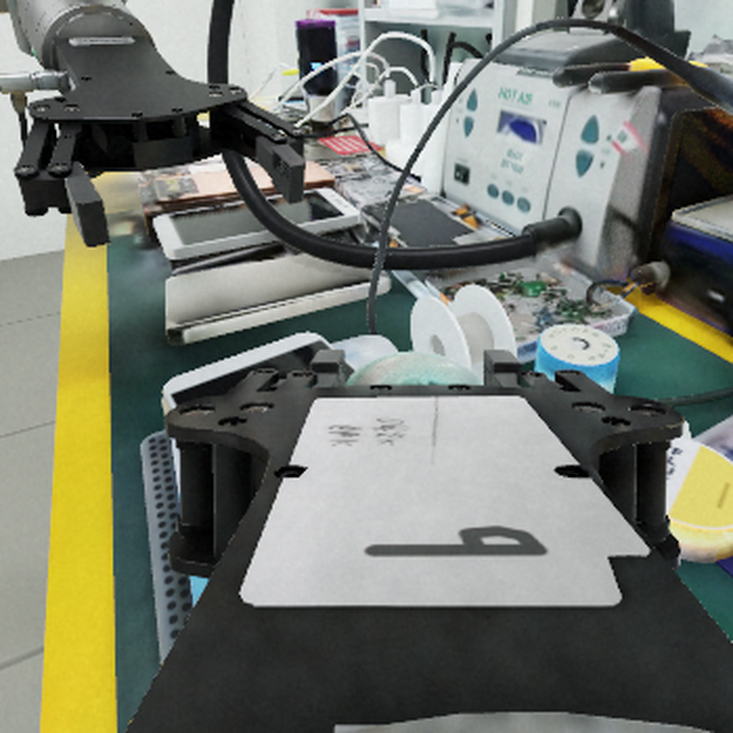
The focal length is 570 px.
- the surface at column 480, row 675 z distance from camera (centimetres): 4
- the surface at column 541, row 237 z distance from camera (centimetres): 35
- the surface at column 160, row 63 camera distance (centimetres): 26
- farther from viewpoint the surface at column 200, row 683 vs the surface at column 417, row 200: surface at column 417, row 200
- sensor-to-surface at column 530, row 262 distance (centimetres): 40
- the surface at column 480, row 675 to the surface at column 160, row 63 straight line (centimetres): 30
- viewer distance to the surface at column 671, row 76 (centimetres): 30
